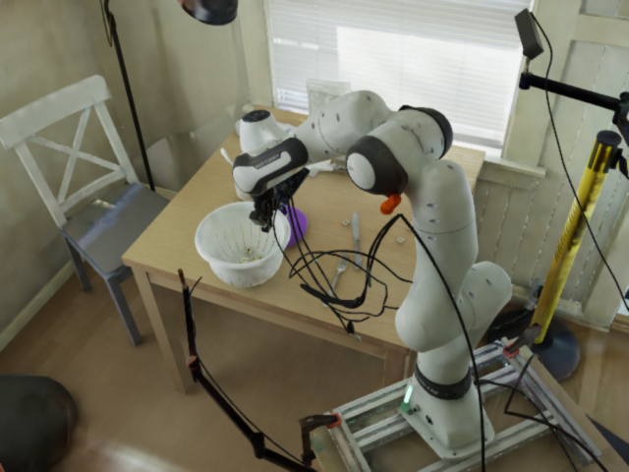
| depth of the pale rectangular panel at (334, 85) (meters) | 2.16 |
| sensor-to-white colander at (219, 266) distance (meters) | 1.59 |
| d(the white colander at (219, 266), the chair at (98, 235)) (meters) | 0.96 |
| range the pale rectangular panel at (334, 85) to pixel (615, 84) (meters) | 0.90 |
| proximity winner pixel (129, 263) vs the chair at (98, 235) | pixel (129, 263) |
